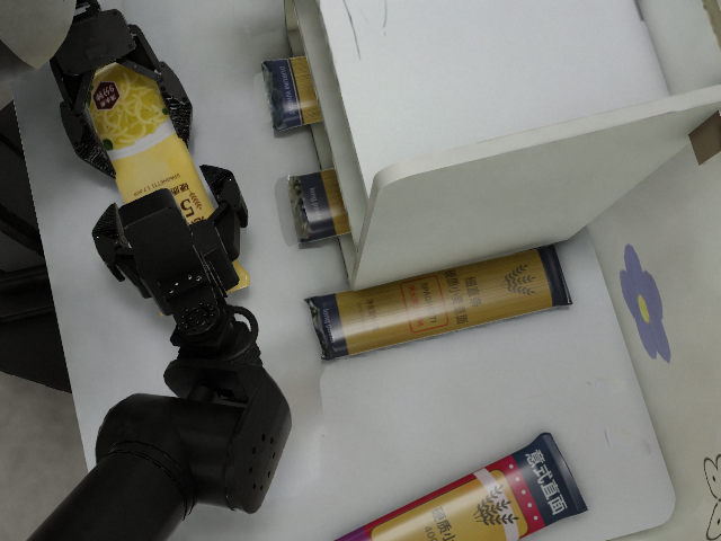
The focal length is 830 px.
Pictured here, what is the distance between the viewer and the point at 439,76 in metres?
0.64

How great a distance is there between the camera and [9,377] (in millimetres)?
1637

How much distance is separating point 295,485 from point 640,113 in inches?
21.27

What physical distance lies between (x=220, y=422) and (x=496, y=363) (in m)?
0.40

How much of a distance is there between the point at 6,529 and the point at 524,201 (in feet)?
4.33

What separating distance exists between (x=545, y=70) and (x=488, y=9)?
0.07m

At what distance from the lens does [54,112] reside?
0.97 meters

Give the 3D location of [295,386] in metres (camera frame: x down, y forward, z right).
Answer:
(0.127, 0.911, -0.071)

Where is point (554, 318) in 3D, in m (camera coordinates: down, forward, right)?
(0.054, 0.931, 0.218)

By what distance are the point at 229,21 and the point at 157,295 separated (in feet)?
1.31

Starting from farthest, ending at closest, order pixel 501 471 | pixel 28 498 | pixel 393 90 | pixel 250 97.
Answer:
pixel 28 498, pixel 250 97, pixel 501 471, pixel 393 90

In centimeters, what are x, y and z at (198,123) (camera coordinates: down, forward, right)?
(-17.2, 96.9, -18.9)

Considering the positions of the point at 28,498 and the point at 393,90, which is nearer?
the point at 393,90

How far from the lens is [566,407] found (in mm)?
912

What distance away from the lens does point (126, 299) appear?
36.47 inches

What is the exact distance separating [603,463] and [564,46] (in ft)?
1.55

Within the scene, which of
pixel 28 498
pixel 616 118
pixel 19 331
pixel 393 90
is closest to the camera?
pixel 616 118

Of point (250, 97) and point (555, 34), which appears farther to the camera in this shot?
point (250, 97)

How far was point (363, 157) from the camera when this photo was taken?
0.62 metres

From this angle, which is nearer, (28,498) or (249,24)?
(249,24)

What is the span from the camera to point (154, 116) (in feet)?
2.97

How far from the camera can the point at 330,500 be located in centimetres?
88.7

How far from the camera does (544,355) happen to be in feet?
3.03
